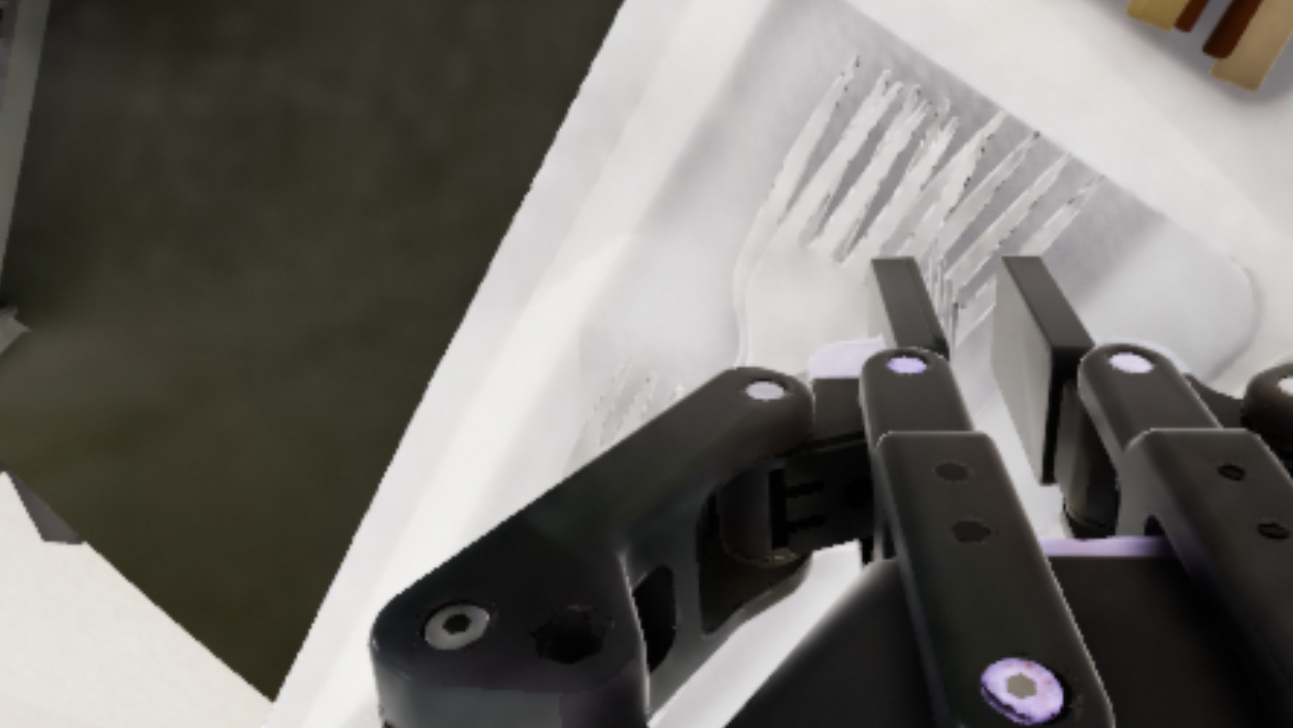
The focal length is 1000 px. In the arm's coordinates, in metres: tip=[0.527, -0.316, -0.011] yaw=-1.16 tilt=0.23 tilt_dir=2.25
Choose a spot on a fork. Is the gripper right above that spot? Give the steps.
Fork: pixel (805, 304)
Spot straight below the gripper: (957, 276)
Error right in the image ≈ -0.028 m
Error up in the image ≈ -0.010 m
Image right, in the arm's axes = (cos(yaw), sin(yaw)) = (cos(-1.16), sin(-1.16)) = (0.399, -0.917)
Image up, in the arm's axes = (-sin(yaw), cos(yaw)) = (0.917, 0.399)
Move = error right * image right + error up * image up = -0.028 * (0.399, -0.917) + (-0.010) * (0.917, 0.399) = (-0.020, 0.022) m
Target = tip + move = (0.527, -0.316) + (-0.020, 0.022) = (0.507, -0.294) m
Distance to move = sqrt((-0.020)^2 + 0.022^2) = 0.030 m
Lined up (within 0.02 m)? 0.030 >= 0.02, so no
